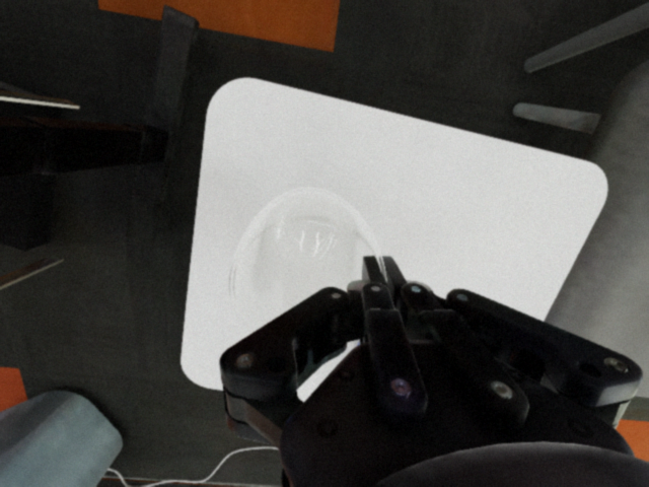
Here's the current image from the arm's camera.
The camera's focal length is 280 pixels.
Input: I need to know which is nearer the camera, the grey furniture leg located at <630, 20> or point <439, 137>.
Output: point <439, 137>
Input: Can you tell how far point <474, 128> is from the camera?
Output: 0.853 meters
Input: Would you say point <357, 439> sits under 0.033 meters away from the camera? Answer yes or no.
Output: no
Input: Which is closer to where the photo was taken from, point <390, 32> or point <122, 457>?
Output: point <390, 32>
Input: What's farther from the viewpoint: point <64, 179> or point <34, 158>?
Output: point <64, 179>
